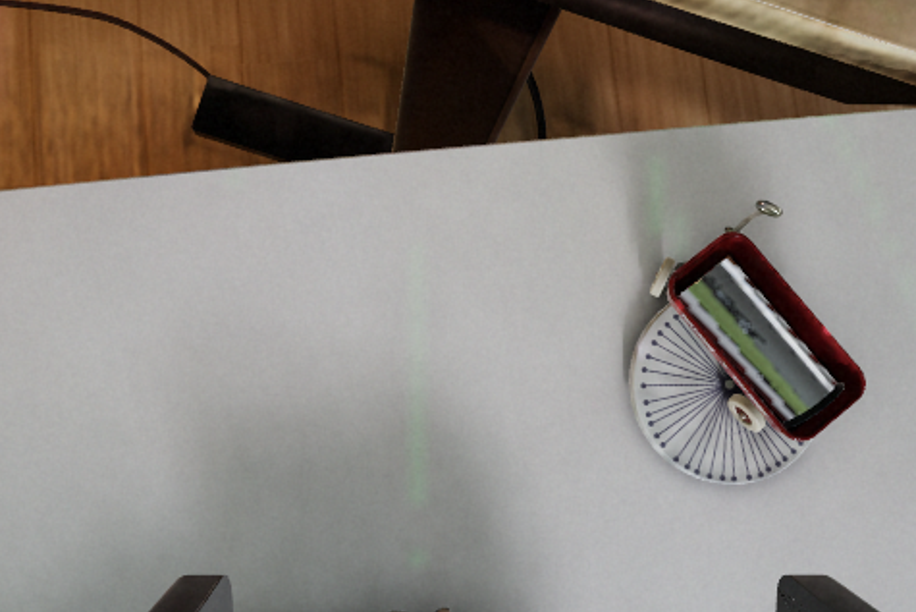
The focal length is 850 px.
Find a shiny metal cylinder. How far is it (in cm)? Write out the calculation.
Pixel: (768, 365)
Edge pixels: (704, 274), (819, 412)
Size in pixels = sqrt((819 - 704)^2 + (412 - 274)^2) = 180 px
True size: about 8.0 cm
Depth = focal length * true size / size in pixels = 850 * 8.0 / 180 = 37.8 cm
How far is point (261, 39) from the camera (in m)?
1.224
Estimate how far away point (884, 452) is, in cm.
45.2
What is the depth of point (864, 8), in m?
0.476
